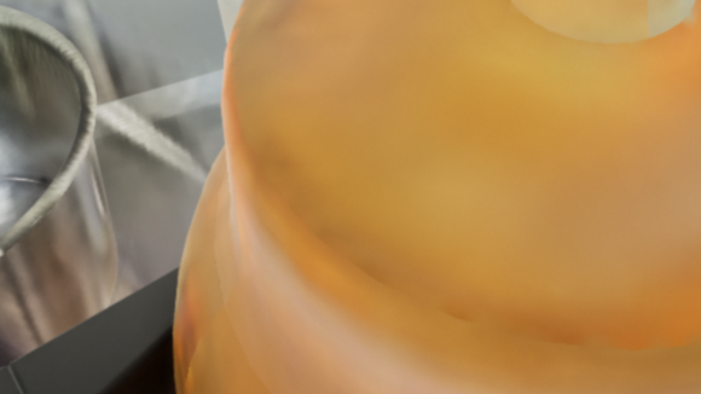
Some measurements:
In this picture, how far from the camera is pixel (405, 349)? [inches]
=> Roughly 2.2 inches
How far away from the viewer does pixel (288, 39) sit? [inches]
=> Roughly 2.5 inches
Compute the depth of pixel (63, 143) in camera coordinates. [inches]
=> Roughly 17.2 inches
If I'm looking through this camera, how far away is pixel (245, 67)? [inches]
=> Roughly 2.5 inches
